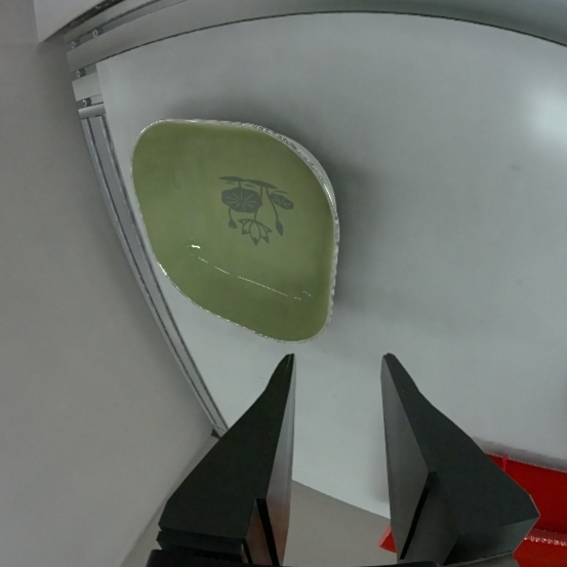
- the green dish at pixel (212,211) relative offset (hand frame): left: 8.3 centimetres, up: 5.4 centimetres and forward: 11.9 centimetres
- hand-cam up/down offset from the gripper axis to pixel (367,148): up: 9.1 centimetres
- hand lateral shift for pixel (367,148): right: 1.5 centimetres
- pixel (368,311) camera depth: 22.3 centimetres
- forward gripper travel left to pixel (367,148): 5.8 centimetres
- pixel (368,311) left/right of gripper: right
